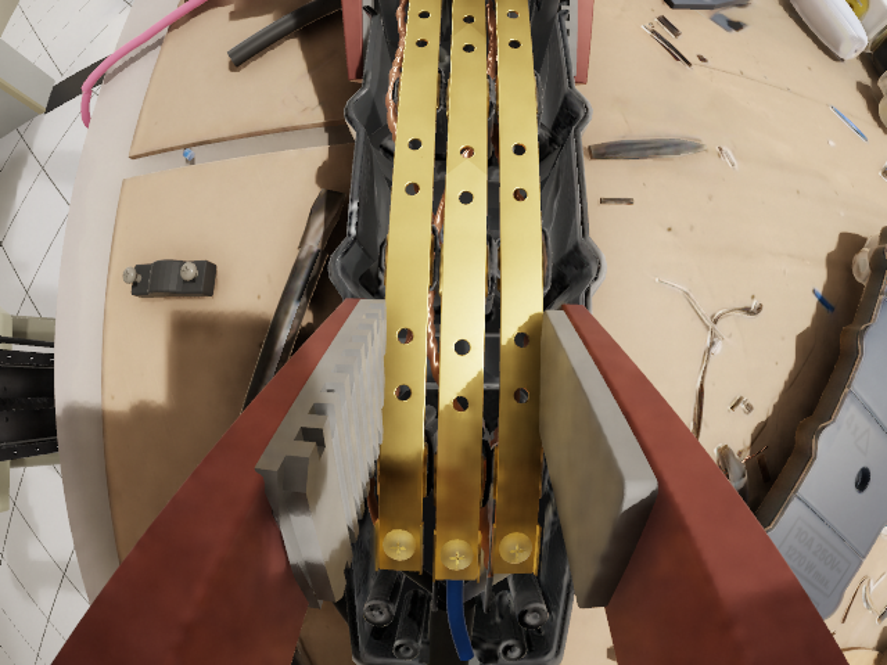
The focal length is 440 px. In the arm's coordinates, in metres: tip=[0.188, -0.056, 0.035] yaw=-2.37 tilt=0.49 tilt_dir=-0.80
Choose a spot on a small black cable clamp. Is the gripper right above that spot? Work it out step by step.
Small black cable clamp: pixel (183, 280)
Where the gripper would land: (460, 362)
Gap right in the image ≈ -0.075 m
Gap up in the image ≈ 0.019 m
Image right, in the arm's axes = (cos(yaw), sin(yaw)) = (cos(-2.37), sin(-2.37)) = (-0.717, -0.697)
Image up, in the arm's axes = (-sin(yaw), cos(yaw)) = (0.697, -0.717)
Move = gap right * image right + gap up * image up = -0.075 * (-0.717, -0.697) + 0.019 * (0.697, -0.717) = (0.067, 0.039) m
Target = tip + move = (0.188, -0.056) + (0.067, 0.039) = (0.255, -0.017) m
Distance to move = sqrt(0.067^2 + 0.039^2) = 0.078 m
Lined up (within 0.02 m)? 0.078 >= 0.02, so no
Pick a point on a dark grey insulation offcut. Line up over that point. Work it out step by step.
Dark grey insulation offcut: pixel (624, 153)
Where the gripper would land: (460, 362)
Gap right in the image ≈ 0.047 m
Gap up in the image ≈ 0.061 m
Image right, in the arm's axes = (cos(yaw), sin(yaw)) = (cos(-2.37), sin(-2.37)) = (-0.717, -0.697)
Image up, in the arm's axes = (-sin(yaw), cos(yaw)) = (0.697, -0.717)
Move = gap right * image right + gap up * image up = 0.047 * (-0.717, -0.697) + 0.061 * (0.697, -0.717) = (0.009, -0.076) m
Target = tip + move = (0.188, -0.056) + (0.009, -0.076) = (0.197, -0.132) m
Distance to move = sqrt(0.009^2 + (-0.076)^2) = 0.077 m
Already lined up (within 0.02 m)? 0.077 >= 0.02, so no
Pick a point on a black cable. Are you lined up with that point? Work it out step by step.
Black cable: pixel (291, 18)
Where the gripper would land: (460, 362)
Gap right in the image ≈ -0.058 m
Gap up in the image ≈ 0.111 m
Image right, in the arm's axes = (cos(yaw), sin(yaw)) = (cos(-2.37), sin(-2.37)) = (-0.717, -0.697)
Image up, in the arm's axes = (-sin(yaw), cos(yaw)) = (0.697, -0.717)
Move = gap right * image right + gap up * image up = -0.058 * (-0.717, -0.697) + 0.111 * (0.697, -0.717) = (0.119, -0.039) m
Target = tip + move = (0.188, -0.056) + (0.119, -0.039) = (0.307, -0.095) m
Distance to move = sqrt(0.119^2 + (-0.039)^2) = 0.125 m
Lined up (within 0.02 m)? 0.125 >= 0.02, so no
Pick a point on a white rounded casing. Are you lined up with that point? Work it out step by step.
White rounded casing: pixel (825, 22)
Where the gripper would land: (460, 362)
Gap right in the image ≈ 0.162 m
Gap up in the image ≈ 0.151 m
Image right, in the arm's axes = (cos(yaw), sin(yaw)) = (cos(-2.37), sin(-2.37)) = (-0.717, -0.697)
Image up, in the arm's axes = (-sin(yaw), cos(yaw)) = (0.697, -0.717)
Move = gap right * image right + gap up * image up = 0.162 * (-0.717, -0.697) + 0.151 * (0.697, -0.717) = (-0.011, -0.221) m
Target = tip + move = (0.188, -0.056) + (-0.011, -0.221) = (0.177, -0.277) m
Distance to move = sqrt((-0.011)^2 + (-0.221)^2) = 0.221 m
Lined up (within 0.02 m)? 0.221 >= 0.02, so no
